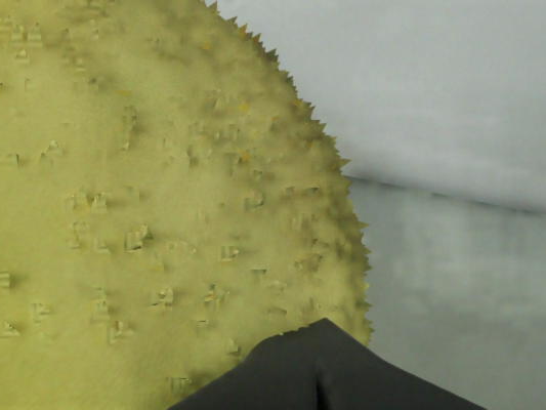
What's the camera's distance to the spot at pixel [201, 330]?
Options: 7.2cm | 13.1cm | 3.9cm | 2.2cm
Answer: 7.2cm
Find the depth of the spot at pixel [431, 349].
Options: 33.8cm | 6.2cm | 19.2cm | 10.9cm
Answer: 19.2cm
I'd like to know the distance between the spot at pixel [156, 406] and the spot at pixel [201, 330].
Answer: 0.9cm
